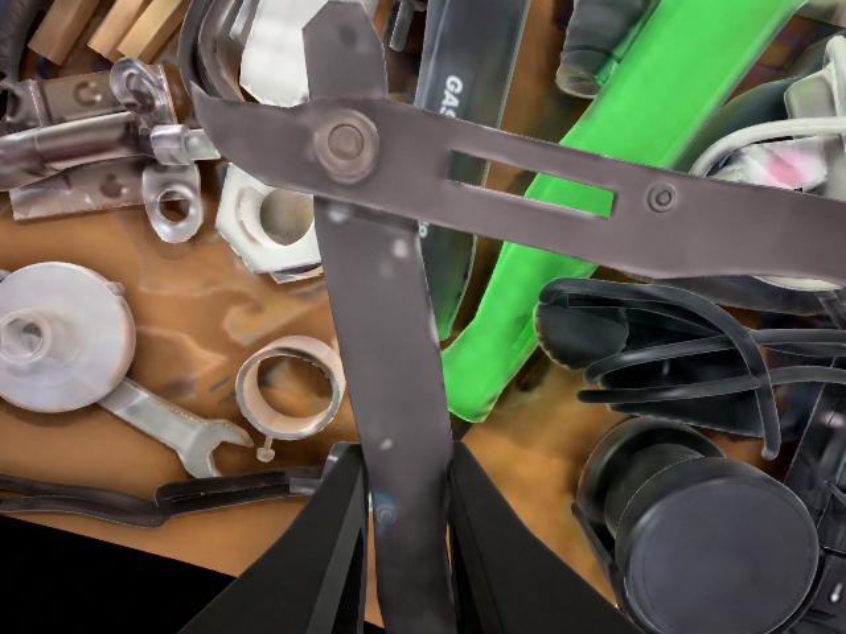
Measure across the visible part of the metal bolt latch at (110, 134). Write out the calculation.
True size ≈ 4.4 cm
Edge pixels: (100, 209), (122, 58)
Apparent size = √((122 - 100)² + (209 - 58)²) = 153 px
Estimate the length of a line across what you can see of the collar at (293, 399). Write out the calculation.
True size ≈ 2.8 cm
Edge pixels: (263, 348), (314, 434)
Apparent size = √((314 - 263)² + (434 - 348)²) = 100 px
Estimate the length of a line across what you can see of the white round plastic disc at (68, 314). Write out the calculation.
True size ≈ 4.4 cm
Edge pixels: (68, 263), (68, 410)
Apparent size = 410 - 263 = 147 px
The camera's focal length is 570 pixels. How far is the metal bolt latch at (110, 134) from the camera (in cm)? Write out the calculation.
Distance = focal length × true size / apparent size = 570 × 4.4 / 153 = 16.4 cm
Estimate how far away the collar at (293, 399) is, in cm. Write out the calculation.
Distance = focal length × true size / apparent size = 570 × 2.8 / 100 = 16.0 cm
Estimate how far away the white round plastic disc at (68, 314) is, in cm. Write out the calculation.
Distance = focal length × true size / apparent size = 570 × 4.4 / 147 = 17.1 cm
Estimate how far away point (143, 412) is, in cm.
17.5
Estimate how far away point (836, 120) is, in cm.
12.4
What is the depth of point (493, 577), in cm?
6.3
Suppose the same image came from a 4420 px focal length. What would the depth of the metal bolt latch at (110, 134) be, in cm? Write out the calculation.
Distance = focal length × true size / apparent size = 4420 × 4.4 / 153 = 127.1 cm
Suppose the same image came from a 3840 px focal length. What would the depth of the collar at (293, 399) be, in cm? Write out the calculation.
Distance = focal length × true size / apparent size = 3840 × 2.8 / 100 = 107.5 cm
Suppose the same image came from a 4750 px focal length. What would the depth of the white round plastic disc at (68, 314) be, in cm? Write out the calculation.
Distance = focal length × true size / apparent size = 4750 × 4.4 / 147 = 142.2 cm
